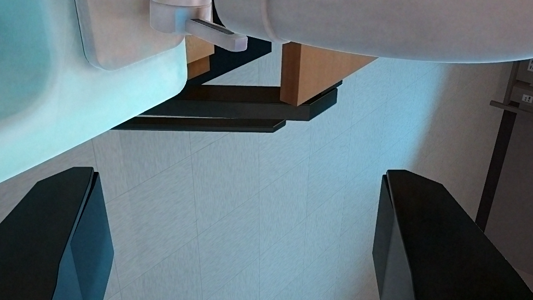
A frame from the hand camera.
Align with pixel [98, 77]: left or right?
Left
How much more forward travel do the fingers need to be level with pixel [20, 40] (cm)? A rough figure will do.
14 cm
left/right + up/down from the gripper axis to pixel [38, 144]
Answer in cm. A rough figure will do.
Left by 9 cm, then down by 5 cm
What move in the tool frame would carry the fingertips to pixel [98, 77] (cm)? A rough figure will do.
Left by 7 cm, then down by 3 cm, then forward by 14 cm
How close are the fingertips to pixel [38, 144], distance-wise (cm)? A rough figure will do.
15 cm
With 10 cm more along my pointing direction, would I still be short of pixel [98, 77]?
Yes
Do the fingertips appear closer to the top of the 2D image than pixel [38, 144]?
No
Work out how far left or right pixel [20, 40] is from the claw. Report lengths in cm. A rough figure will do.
Left by 10 cm
